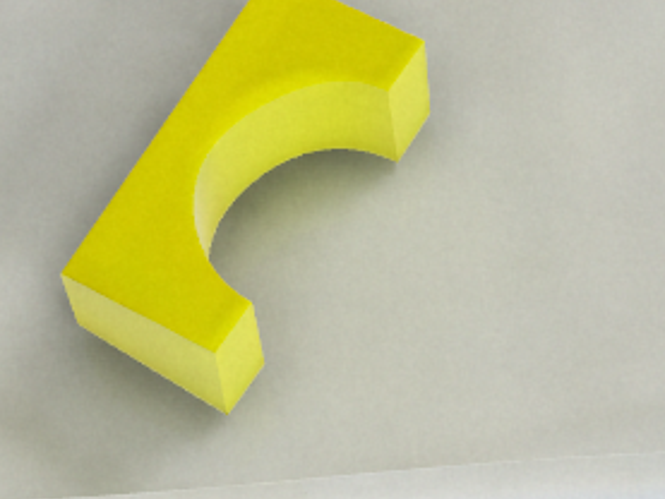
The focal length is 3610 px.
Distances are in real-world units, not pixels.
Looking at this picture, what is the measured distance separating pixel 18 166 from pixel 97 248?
0.045 meters

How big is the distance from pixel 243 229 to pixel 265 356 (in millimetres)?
22

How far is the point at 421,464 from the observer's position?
0.579 meters

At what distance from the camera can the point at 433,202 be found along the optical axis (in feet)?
1.949

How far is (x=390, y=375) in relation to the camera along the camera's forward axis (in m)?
0.584

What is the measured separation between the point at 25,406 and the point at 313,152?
6.4 centimetres

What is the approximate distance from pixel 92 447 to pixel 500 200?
0.078 meters

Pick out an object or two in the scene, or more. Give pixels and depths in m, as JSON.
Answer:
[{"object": "white cable", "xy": [536, 490], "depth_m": 0.467}, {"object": "yellow block", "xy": [166, 212], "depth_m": 0.561}]

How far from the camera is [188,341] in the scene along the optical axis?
55.5 centimetres

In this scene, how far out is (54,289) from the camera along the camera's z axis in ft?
1.942

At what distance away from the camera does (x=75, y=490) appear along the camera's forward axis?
0.580 metres

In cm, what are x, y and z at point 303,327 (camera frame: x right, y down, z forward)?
(-0.5, 1.3, 58.8)

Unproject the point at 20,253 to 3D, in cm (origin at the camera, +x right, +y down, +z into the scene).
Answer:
(-5.2, 0.1, 59.4)

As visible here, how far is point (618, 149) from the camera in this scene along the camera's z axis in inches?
23.45

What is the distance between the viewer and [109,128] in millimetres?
601
